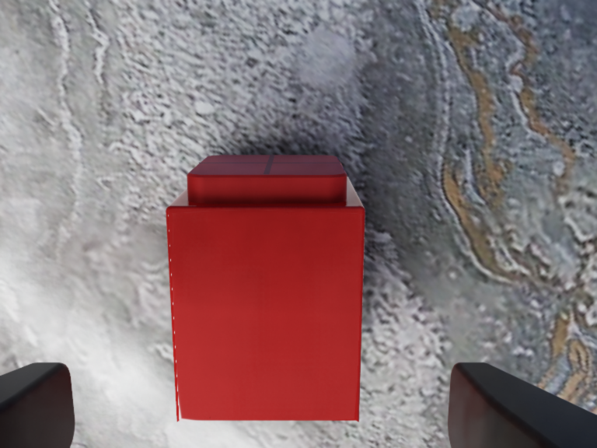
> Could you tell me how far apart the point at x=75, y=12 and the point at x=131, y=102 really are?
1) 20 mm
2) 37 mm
1
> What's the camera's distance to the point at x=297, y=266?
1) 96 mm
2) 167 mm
1
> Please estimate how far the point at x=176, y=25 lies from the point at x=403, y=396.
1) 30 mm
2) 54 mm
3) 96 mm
3
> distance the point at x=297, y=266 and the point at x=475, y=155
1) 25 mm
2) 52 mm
2
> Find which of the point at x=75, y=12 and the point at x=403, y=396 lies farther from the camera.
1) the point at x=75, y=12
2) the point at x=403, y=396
2
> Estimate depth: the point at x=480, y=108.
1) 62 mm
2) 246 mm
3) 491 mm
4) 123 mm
4
